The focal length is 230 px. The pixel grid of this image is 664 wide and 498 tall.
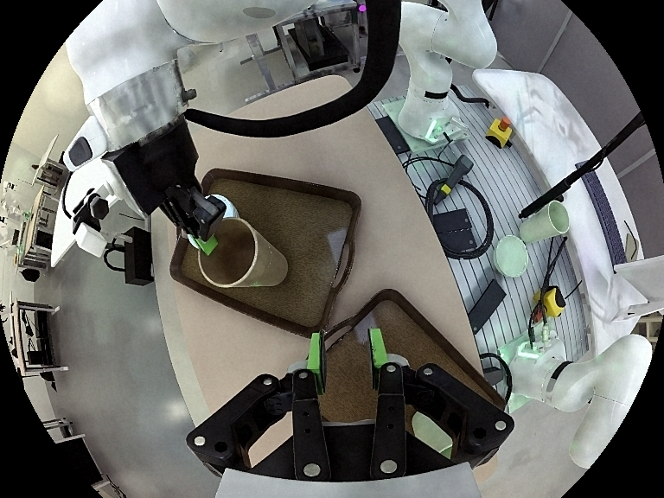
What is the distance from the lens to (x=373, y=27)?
0.09m

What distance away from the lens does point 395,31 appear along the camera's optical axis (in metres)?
0.10

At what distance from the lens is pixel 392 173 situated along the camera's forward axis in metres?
0.47

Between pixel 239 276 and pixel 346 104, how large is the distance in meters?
0.29

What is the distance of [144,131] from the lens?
0.384 feet

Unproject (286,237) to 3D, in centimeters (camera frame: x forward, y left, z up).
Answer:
(46.0, 9.1, 2.3)

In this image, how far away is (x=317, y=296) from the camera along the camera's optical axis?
427mm

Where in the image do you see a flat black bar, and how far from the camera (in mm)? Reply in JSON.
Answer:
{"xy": [494, 293], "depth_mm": 513}

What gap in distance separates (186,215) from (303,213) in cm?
27.3

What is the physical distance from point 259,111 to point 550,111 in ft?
3.75

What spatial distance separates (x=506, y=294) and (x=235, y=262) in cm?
65.8

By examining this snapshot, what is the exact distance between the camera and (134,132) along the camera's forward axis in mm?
111

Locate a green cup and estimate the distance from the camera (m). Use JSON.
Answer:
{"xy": [553, 219], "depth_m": 0.432}

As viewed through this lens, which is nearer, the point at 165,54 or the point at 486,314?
the point at 165,54

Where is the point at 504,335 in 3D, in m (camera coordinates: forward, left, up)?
(0.492, -0.479, -0.241)

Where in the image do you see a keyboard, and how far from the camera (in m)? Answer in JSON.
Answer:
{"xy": [585, 178], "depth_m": 0.456}

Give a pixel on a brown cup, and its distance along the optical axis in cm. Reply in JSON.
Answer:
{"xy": [233, 253], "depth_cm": 34.1}

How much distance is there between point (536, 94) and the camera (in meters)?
0.57

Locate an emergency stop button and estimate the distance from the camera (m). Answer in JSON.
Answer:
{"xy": [553, 309], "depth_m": 0.409}

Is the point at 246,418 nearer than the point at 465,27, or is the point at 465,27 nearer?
the point at 246,418

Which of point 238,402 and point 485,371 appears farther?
point 485,371

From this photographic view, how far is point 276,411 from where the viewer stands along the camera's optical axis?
0.331ft
